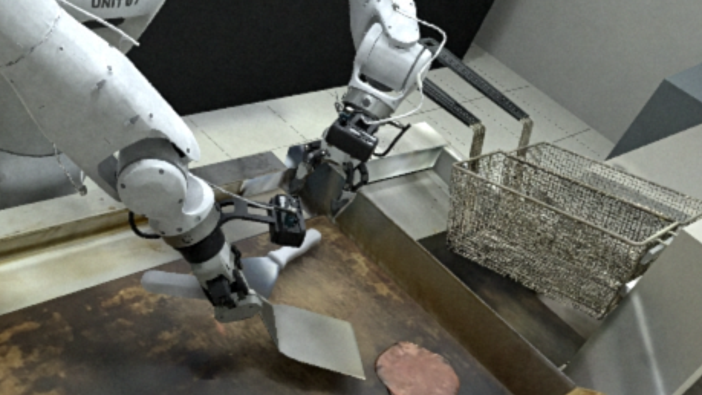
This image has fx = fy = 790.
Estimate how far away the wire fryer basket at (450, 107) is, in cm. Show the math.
Physical span ≈ 20.3 cm
Edges: (487, 267), (544, 167)
Span in pixels = √((544 − 487)² + (267 − 167)²) = 115 px
Depth = focal length × physical span ÷ span in pixels = 790 × 20.3 ÷ 115 = 139.5 cm
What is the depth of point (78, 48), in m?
0.725
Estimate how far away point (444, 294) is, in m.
1.259
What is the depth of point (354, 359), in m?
1.092
